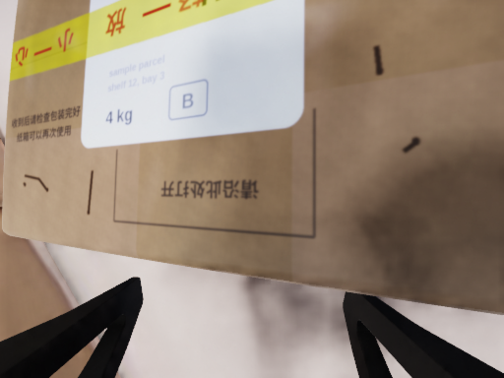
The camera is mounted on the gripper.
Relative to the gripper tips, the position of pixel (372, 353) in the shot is lower.
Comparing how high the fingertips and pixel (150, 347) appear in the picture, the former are higher.
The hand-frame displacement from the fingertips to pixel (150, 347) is 3.0 inches left, 4.2 inches down and 1.9 inches forward.
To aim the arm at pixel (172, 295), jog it 2.3 inches left and 2.5 inches down.
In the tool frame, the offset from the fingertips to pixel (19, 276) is 7.9 inches left, 2.7 inches down and 3.3 inches forward.
